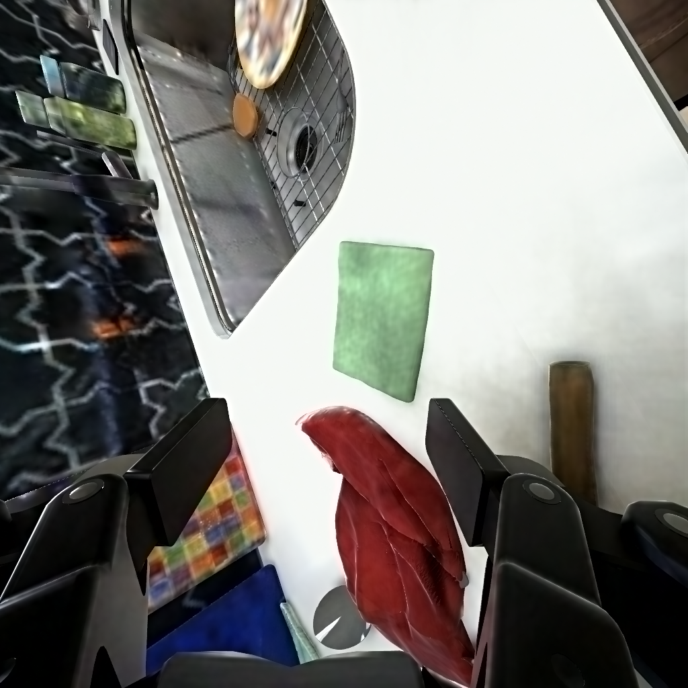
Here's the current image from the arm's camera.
How far does the green sponge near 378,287 sit to either side of the jaws? (in cm) Return JSON. Positive means right. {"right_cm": 2.9}
How far ahead of your fingertips is the dark red cloth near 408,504, counting only the way the gripper faces? (in cm) Return JSON. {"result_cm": 5.5}
How far should the end effector advance along its axis to be level with the green sponge? (in cm) Return JSON. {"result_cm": 9.0}
Lateral shift needed to align the end effector with the dark red cloth? (in cm) Return JSON. Count right as positive. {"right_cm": 5.2}
Is the wooden spoon near 580,405 less than 20 cm from where the fingers end? Return JSON. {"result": true}
Does the surface at 418,660 lie closer than 40 cm to the tips of the claw? Return JSON. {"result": true}
Along the line the hand is pointing, how far ahead of the fingertips does the surface at 558,369 lie? (in cm) Return JSON. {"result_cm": 1.5}
